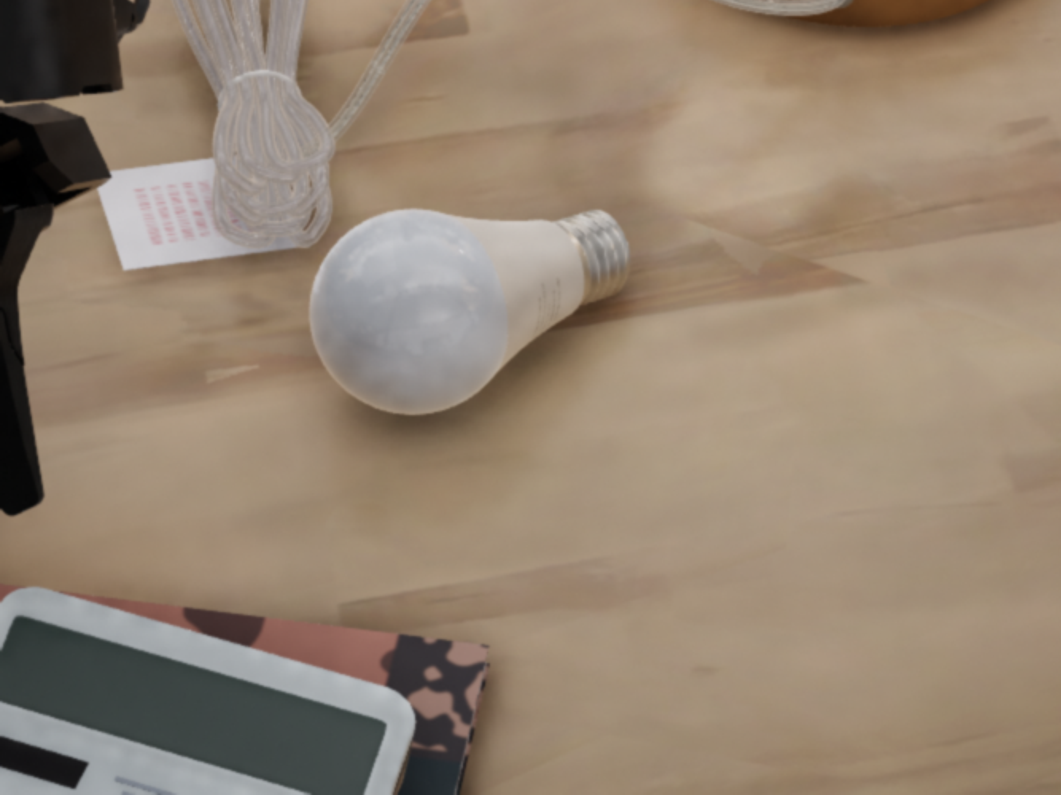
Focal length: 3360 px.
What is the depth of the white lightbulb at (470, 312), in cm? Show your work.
True size: about 5.2 cm
Edge pixels: (470, 218), (470, 397)
Size in the image = 397 - 218 = 179 px
Distance = focal length * true size / size in the image = 3360 * 5.2 / 179 = 97.6 cm
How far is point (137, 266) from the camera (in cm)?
102.3
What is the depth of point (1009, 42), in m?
1.10
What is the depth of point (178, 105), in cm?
108.0
